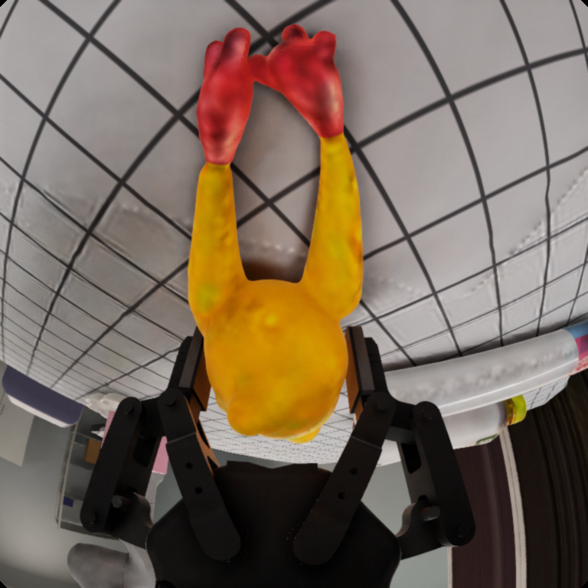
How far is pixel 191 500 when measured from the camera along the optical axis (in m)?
0.07

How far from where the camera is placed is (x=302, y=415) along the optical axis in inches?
4.03

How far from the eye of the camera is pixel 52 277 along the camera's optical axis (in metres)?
0.13

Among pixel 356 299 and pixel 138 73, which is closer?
pixel 138 73

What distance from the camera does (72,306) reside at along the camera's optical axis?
15.6 cm

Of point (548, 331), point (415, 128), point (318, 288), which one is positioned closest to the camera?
point (415, 128)

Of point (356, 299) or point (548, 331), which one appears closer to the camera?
point (356, 299)

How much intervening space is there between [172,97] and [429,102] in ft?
0.28

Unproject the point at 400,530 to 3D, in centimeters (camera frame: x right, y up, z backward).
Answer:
(3.8, -8.5, -7.1)

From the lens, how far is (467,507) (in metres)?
0.06

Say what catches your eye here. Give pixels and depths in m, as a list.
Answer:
- rubber chicken [285, 368]: 0.097 m

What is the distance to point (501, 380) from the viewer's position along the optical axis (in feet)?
0.56

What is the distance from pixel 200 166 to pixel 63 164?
0.07m

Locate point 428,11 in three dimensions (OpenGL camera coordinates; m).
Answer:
(0.040, 0.085, -0.047)

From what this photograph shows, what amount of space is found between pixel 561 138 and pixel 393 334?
5.93 inches

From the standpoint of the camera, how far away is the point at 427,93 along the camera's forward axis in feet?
0.23

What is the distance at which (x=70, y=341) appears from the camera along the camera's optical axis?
19.6 cm

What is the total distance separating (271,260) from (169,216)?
5.0 cm
